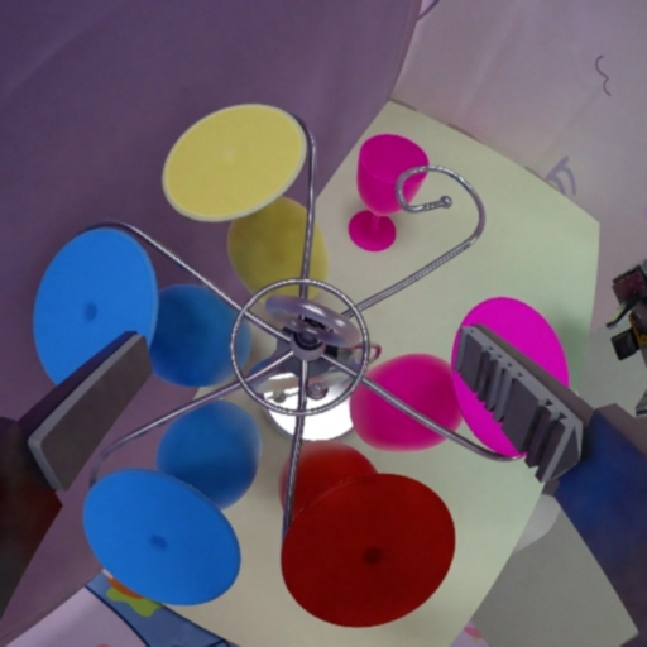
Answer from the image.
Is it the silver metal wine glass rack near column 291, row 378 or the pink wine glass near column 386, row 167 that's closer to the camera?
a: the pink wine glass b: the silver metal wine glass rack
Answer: b
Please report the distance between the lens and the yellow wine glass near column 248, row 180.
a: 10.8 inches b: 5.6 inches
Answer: b
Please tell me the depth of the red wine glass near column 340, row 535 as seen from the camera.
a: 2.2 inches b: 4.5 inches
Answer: b
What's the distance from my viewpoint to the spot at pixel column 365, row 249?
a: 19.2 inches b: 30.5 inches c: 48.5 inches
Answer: a
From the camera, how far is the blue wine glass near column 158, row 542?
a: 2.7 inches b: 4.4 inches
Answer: b
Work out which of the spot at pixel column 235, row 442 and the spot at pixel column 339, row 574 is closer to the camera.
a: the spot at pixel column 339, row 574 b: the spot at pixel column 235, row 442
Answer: a
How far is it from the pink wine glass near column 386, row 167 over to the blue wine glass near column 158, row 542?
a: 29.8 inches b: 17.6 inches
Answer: b
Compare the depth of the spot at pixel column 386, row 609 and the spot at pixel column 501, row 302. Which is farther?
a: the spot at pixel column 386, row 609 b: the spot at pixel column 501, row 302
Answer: b
